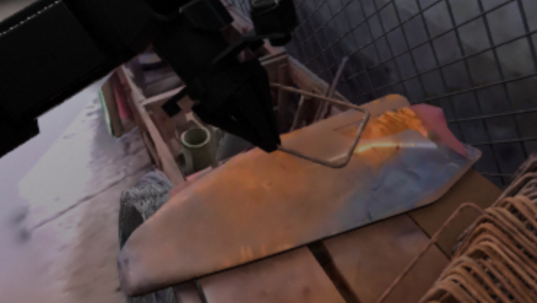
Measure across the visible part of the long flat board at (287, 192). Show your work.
Physical size ≈ 56.1 cm
Opposite edges: (124, 245), (435, 145)
Size in the image = √((435 − 124)² + (245 − 145)²) = 327 px
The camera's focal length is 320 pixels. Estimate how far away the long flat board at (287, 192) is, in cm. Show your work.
Depth = focal length × physical size / size in the image = 320 × 56.1 / 327 = 54.9 cm
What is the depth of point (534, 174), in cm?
35.8
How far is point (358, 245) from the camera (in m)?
0.499
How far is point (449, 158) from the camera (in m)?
0.593
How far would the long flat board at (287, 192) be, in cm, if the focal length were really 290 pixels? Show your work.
Depth = focal length × physical size / size in the image = 290 × 56.1 / 327 = 49.8 cm
